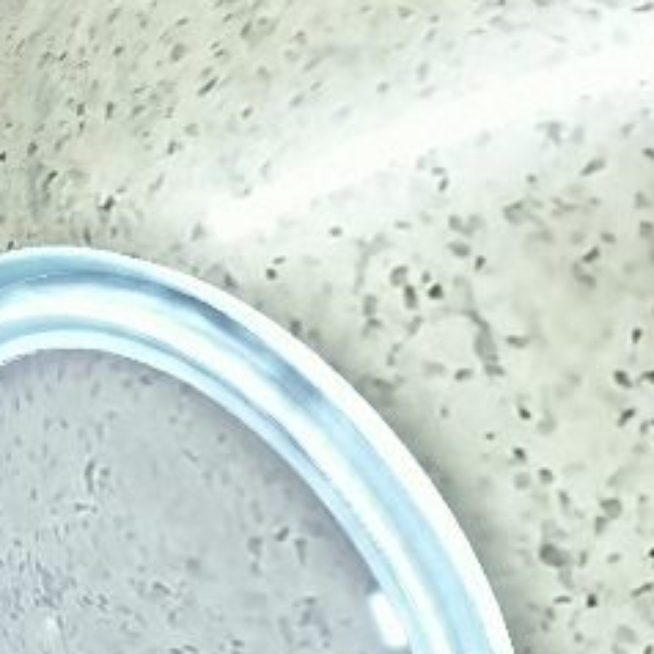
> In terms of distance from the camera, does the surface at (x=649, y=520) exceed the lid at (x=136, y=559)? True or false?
false
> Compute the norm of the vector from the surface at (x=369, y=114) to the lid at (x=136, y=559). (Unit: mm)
94 mm
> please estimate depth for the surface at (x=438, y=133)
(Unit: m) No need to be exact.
0.10 m
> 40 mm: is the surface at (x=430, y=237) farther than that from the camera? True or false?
true
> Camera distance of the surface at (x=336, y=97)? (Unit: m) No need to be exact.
0.11 m
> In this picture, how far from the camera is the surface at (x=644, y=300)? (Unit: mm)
86 mm
